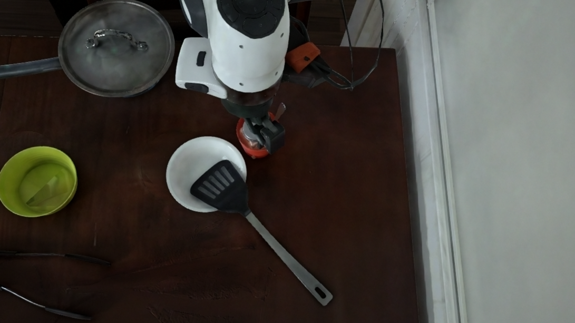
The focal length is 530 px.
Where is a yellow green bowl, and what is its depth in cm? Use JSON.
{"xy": [32, 186], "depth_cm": 90.6}
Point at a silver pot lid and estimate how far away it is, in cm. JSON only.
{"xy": [103, 57], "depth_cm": 90.9}
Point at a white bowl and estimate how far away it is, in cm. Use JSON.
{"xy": [189, 171], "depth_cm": 95.8}
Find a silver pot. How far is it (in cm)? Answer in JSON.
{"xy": [49, 65], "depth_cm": 89.4}
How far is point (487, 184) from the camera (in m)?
0.75
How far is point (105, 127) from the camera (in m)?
0.96
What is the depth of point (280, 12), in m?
0.53
